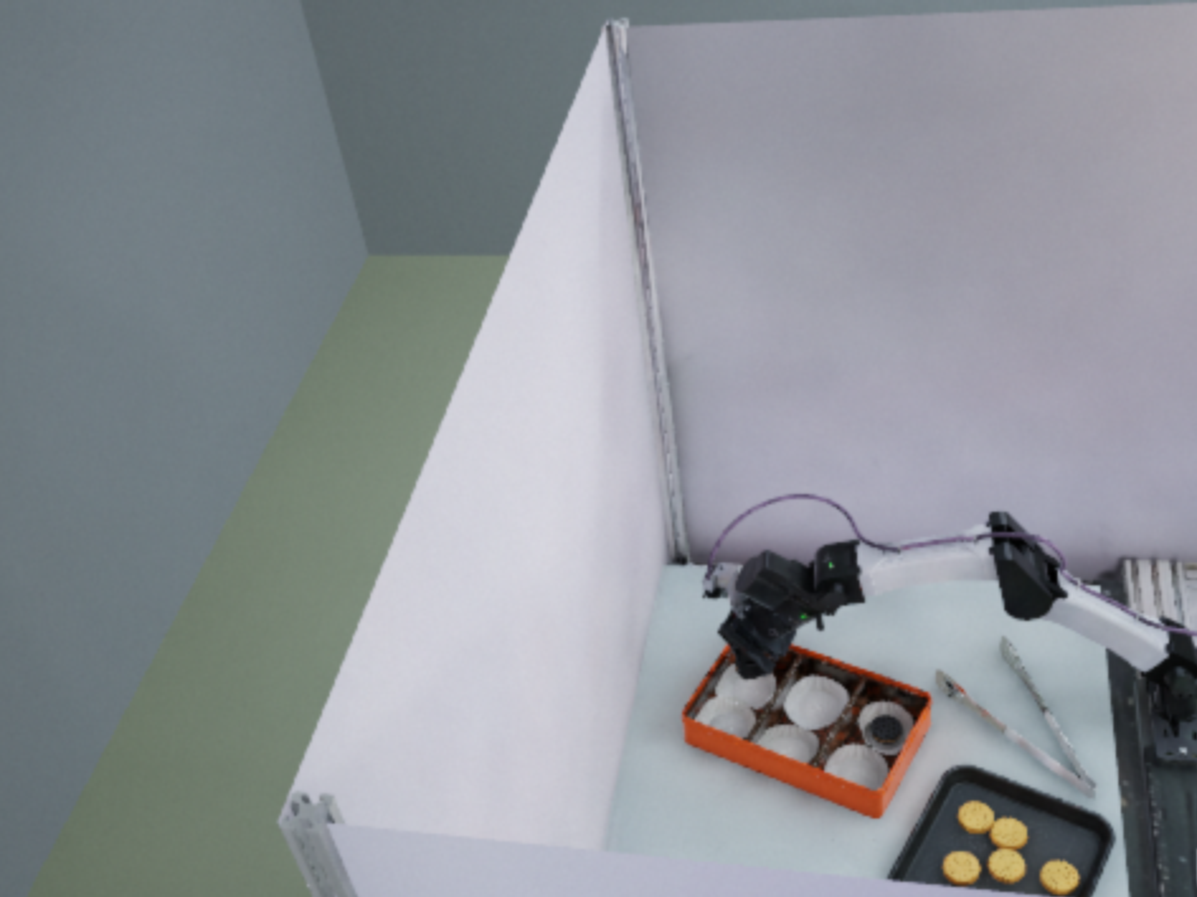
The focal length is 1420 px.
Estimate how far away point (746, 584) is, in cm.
195.2
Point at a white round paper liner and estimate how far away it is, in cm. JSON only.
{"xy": [825, 700], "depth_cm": 215.0}
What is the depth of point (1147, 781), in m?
1.983
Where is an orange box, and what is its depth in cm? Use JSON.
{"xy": [787, 766], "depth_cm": 202.2}
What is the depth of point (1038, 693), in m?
2.083
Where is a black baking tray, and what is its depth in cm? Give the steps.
Position in the image: (959, 786)
Endpoints: (916, 821), (1115, 842)
Apparent size = √((1115 - 916)² + (842 - 821)²) = 200 px
Real size ≈ 26.0 cm
Distance from the camera = focal length · real size / apparent size = 1420 · 26.0 / 200 = 184.6 cm
